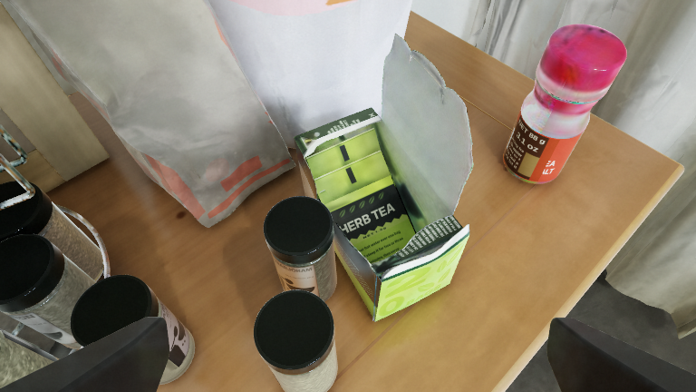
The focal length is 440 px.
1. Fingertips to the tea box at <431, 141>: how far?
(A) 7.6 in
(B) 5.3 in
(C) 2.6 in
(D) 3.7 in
A
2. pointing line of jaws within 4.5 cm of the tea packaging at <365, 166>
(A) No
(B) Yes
B
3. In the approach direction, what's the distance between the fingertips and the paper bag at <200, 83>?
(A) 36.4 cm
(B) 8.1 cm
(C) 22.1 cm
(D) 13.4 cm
C
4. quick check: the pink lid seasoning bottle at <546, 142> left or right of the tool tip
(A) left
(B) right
B
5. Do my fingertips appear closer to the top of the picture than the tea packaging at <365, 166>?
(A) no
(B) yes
A
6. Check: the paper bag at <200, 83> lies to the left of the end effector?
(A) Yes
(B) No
A
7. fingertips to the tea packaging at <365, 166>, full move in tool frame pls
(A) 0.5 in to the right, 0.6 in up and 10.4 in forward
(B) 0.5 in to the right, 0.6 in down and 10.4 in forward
B
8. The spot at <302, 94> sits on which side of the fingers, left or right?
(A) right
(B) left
B
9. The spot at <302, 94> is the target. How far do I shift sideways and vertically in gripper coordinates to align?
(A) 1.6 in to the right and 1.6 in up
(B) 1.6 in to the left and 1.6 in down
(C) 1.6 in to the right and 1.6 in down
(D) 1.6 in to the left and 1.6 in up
D
